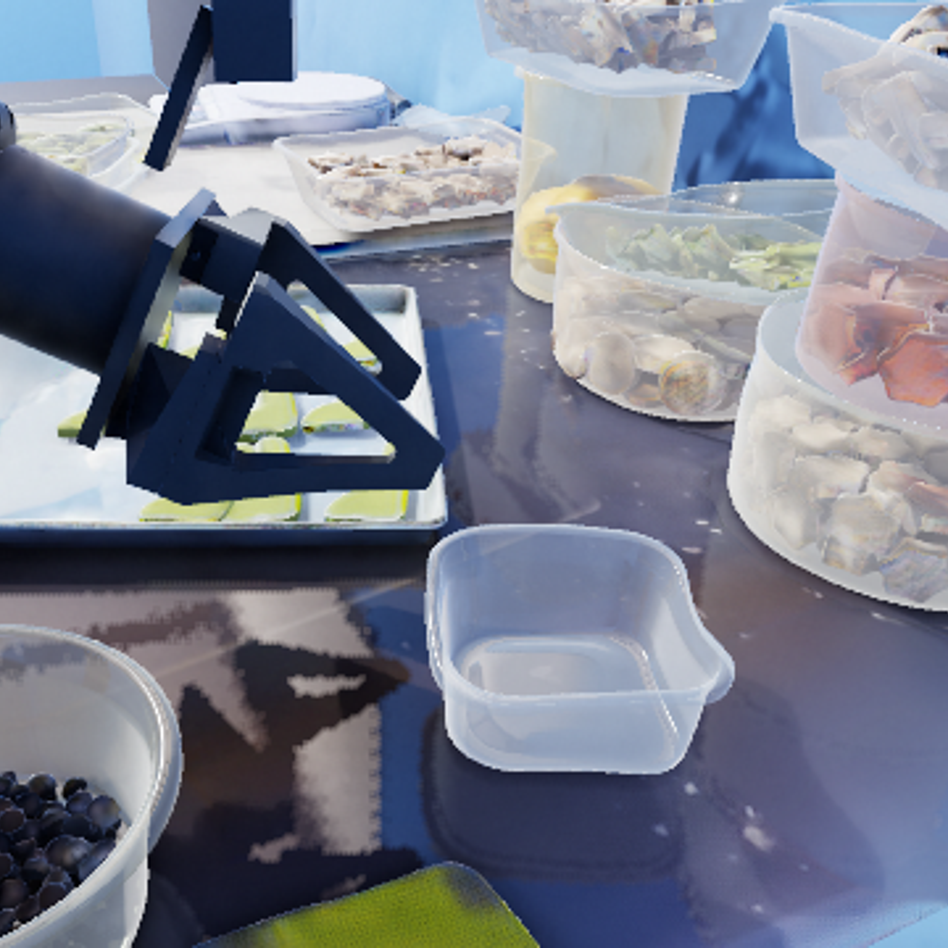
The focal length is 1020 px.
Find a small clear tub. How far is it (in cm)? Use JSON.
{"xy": [562, 670], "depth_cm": 36.4}
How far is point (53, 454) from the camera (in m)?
0.48
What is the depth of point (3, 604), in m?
0.39
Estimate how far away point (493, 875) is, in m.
0.29
